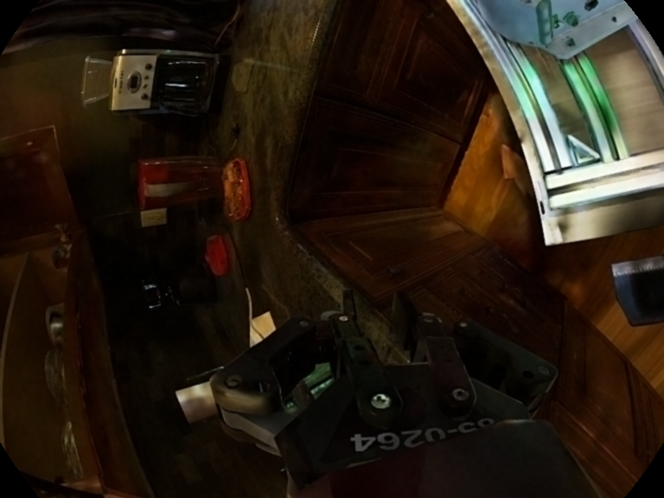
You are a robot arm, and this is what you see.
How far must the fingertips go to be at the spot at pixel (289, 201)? 43.8 cm, roughly.
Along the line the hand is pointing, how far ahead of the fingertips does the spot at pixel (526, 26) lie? Looks like 4.7 cm.
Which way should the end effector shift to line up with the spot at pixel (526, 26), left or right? Right, as far as I can tell.
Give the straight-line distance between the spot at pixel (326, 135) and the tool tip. That's about 45.0 cm.
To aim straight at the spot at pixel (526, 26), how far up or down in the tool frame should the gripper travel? It's 26.2 cm up.
